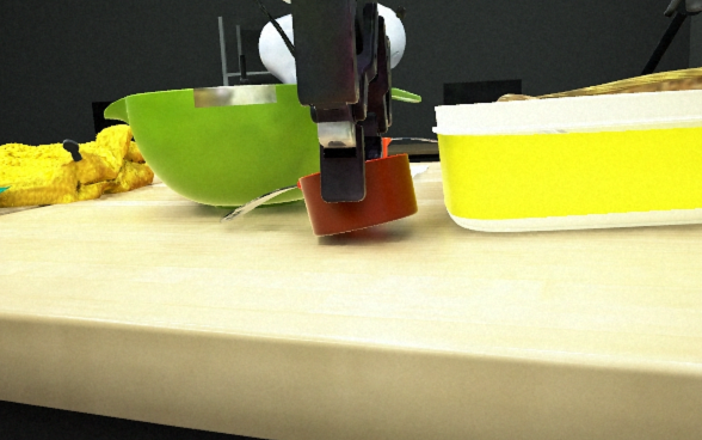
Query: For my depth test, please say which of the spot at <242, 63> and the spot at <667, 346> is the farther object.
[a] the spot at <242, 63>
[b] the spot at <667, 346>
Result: a
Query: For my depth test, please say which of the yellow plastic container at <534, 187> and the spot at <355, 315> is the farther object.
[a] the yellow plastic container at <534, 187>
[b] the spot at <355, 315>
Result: a
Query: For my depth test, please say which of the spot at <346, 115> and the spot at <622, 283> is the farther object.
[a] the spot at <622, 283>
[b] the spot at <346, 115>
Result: b
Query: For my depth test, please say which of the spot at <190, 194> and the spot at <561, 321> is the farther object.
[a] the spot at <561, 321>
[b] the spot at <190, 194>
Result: b
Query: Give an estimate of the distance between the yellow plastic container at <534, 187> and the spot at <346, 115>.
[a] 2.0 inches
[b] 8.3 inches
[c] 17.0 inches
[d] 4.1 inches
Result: d
